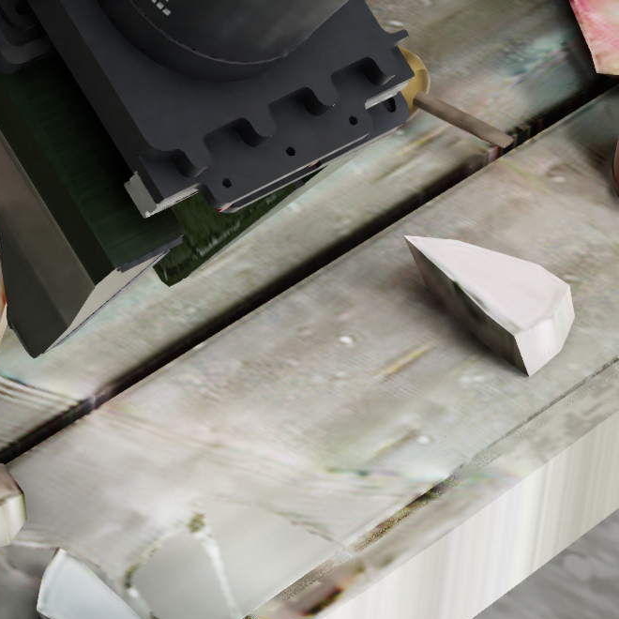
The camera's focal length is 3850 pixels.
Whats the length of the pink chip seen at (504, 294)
close to 52 millimeters
